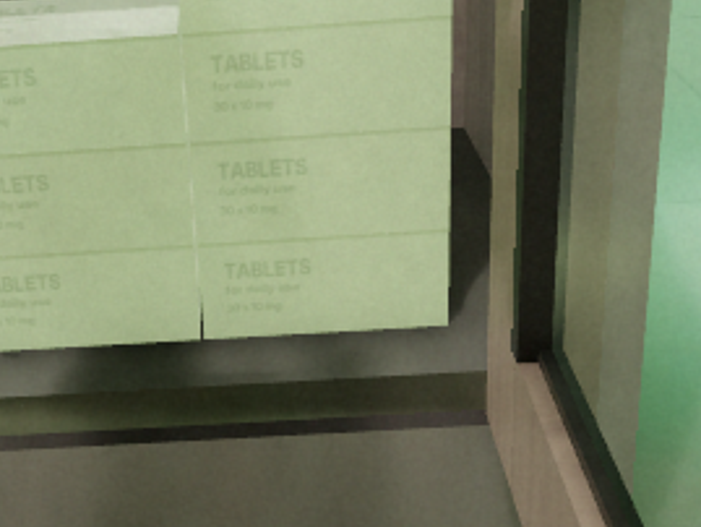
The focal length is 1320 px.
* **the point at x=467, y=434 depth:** 74 cm
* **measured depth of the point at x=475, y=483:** 76 cm
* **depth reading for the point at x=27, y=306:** 75 cm
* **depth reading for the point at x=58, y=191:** 72 cm
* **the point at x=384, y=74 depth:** 71 cm
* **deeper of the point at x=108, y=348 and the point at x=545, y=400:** The point at x=108, y=348
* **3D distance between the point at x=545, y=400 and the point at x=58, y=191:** 29 cm
